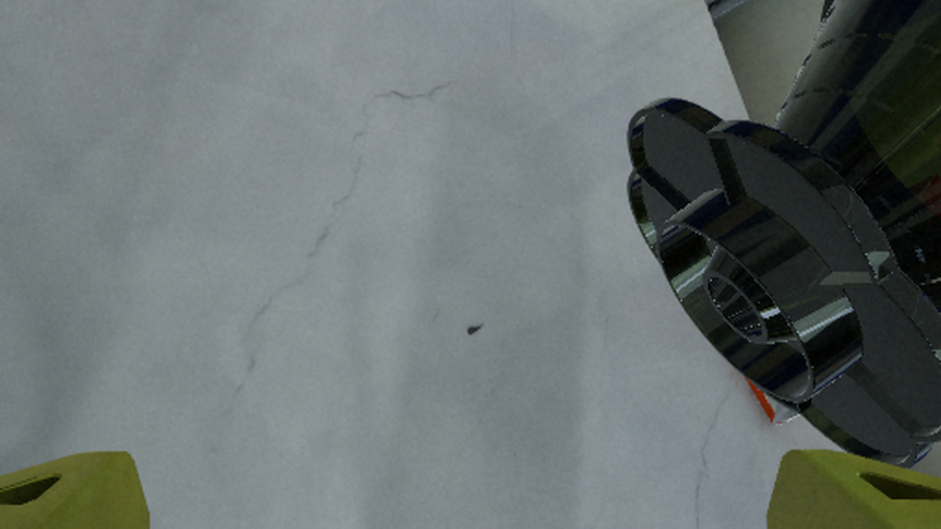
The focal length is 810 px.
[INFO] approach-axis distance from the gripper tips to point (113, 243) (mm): 145
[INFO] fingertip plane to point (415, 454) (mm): 155
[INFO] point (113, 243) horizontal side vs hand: left
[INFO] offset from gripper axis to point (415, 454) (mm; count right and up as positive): [-13, -147]
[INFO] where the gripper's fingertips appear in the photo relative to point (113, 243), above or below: below
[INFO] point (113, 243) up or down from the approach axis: down
